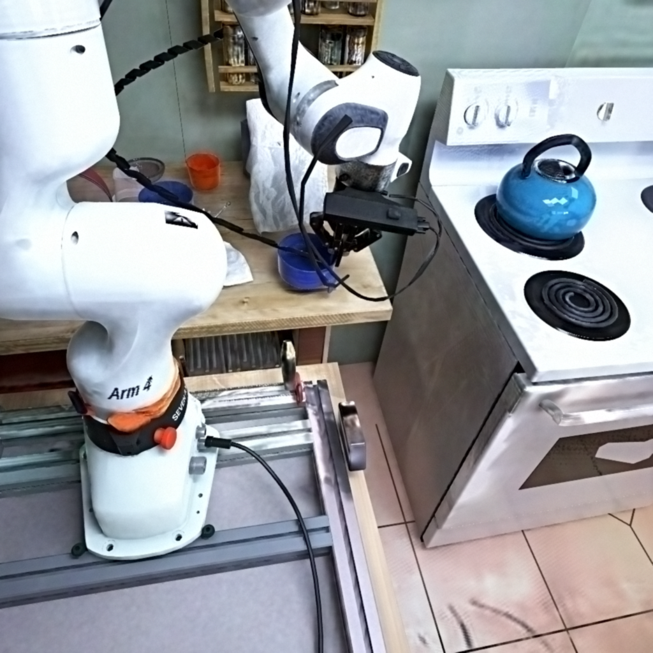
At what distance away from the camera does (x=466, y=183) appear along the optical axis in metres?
1.234

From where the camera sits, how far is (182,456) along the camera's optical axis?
622mm

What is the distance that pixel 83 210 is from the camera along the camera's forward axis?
0.439 m

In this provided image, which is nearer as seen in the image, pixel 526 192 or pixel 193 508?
pixel 193 508

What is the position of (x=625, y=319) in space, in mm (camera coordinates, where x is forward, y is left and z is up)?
(951, -558, 13)

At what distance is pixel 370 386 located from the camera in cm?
192.0

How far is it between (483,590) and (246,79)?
1.472m

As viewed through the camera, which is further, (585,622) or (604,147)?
(585,622)

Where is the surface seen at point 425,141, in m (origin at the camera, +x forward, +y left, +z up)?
(1.327, -0.259, 0.482)

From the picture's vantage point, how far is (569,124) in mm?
1151

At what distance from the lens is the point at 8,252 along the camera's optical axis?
40.5cm

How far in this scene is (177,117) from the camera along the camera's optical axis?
45.11 inches

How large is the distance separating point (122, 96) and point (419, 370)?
3.248 ft

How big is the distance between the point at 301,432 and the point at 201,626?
0.277 meters

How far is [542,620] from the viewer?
1.422 m

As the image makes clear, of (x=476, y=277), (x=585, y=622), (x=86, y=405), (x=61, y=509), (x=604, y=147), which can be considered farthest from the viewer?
(x=585, y=622)

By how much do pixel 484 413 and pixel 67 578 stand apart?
78.6 centimetres
